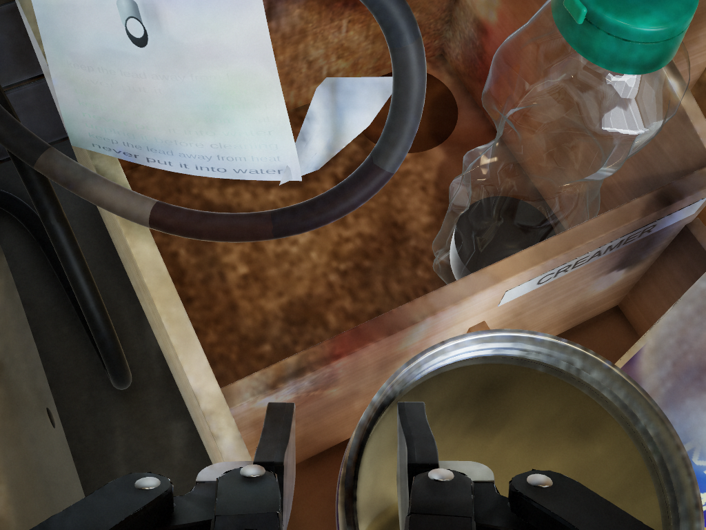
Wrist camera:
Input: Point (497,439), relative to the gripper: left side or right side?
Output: right
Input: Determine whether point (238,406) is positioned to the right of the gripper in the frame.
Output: no
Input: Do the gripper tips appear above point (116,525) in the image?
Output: yes
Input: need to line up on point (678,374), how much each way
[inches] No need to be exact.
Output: right 4 inches, up 0 inches
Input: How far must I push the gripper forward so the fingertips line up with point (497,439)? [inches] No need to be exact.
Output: 2 inches
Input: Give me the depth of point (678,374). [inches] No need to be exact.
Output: 9 inches
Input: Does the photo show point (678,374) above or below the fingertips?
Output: above
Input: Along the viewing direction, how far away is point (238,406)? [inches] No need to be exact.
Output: 10 inches
